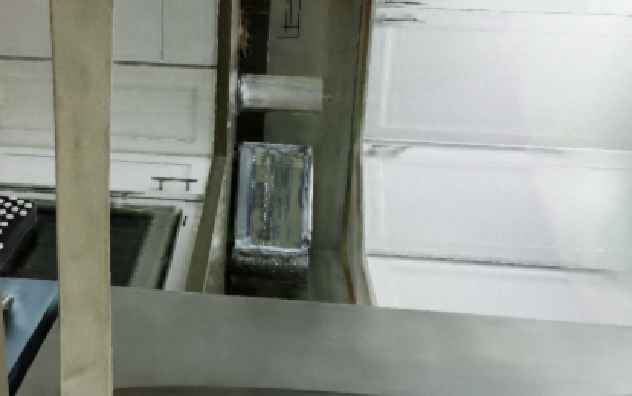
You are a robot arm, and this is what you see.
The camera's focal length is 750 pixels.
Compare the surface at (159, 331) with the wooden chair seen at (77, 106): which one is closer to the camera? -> The wooden chair seen at (77, 106)
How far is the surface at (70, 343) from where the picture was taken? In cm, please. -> 61.9cm
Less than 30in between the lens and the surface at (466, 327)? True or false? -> False
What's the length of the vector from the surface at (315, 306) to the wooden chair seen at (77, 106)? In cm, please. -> 90.4cm
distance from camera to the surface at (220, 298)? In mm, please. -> 1379mm
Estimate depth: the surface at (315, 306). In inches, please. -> 54.7in
